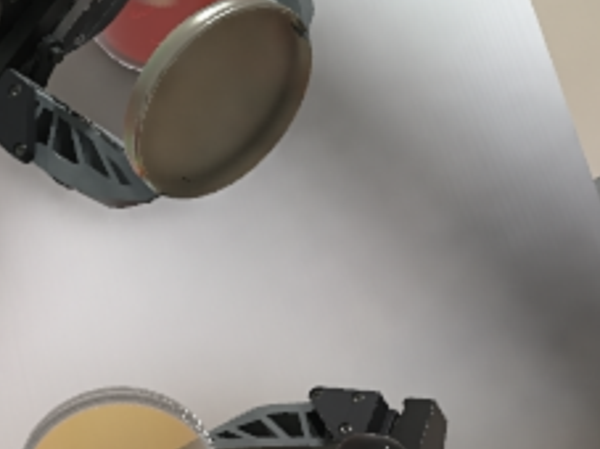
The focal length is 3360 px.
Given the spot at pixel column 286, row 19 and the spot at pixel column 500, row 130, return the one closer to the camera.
The spot at pixel column 286, row 19, it seems.
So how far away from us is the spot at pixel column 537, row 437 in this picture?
About 1.47 m.
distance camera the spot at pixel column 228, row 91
1.24 m, roughly.
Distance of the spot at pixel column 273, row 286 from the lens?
Its depth is about 1.51 m.
